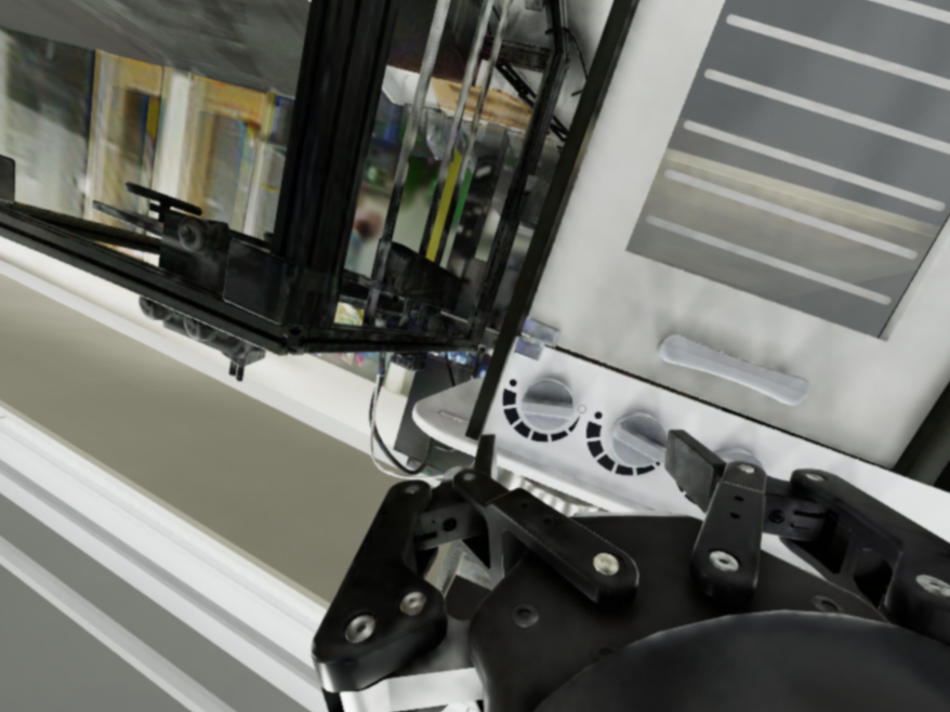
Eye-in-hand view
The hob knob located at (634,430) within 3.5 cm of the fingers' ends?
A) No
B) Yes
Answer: A
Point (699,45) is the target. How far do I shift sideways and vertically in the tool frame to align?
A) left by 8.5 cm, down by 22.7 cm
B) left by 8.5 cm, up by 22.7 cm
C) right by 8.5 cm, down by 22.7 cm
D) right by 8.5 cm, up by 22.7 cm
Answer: D
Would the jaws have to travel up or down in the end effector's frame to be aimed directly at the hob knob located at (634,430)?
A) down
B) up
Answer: A
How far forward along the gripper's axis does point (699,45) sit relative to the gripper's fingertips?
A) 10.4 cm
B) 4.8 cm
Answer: A
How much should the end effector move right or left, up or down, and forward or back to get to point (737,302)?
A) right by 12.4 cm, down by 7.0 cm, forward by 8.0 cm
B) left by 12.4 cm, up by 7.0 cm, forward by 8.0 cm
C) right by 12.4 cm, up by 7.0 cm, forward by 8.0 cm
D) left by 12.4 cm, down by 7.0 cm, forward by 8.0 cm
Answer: C
